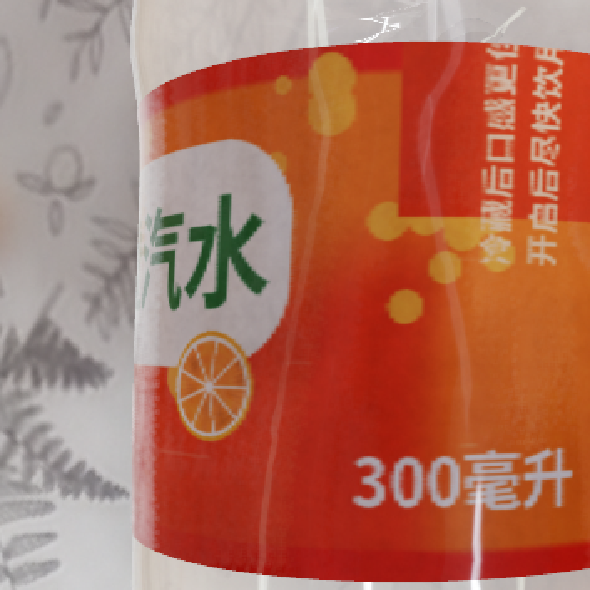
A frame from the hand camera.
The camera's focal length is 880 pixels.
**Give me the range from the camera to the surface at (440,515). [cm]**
Roughly 6.6 cm from the viewpoint.

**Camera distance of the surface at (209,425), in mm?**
I'd say 73 mm.

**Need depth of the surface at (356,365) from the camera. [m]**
Roughly 0.067 m.

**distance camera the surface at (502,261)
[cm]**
The camera is 6.7 cm from the surface at (502,261).

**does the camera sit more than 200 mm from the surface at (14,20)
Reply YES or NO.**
NO

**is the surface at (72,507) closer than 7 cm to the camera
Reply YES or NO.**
NO

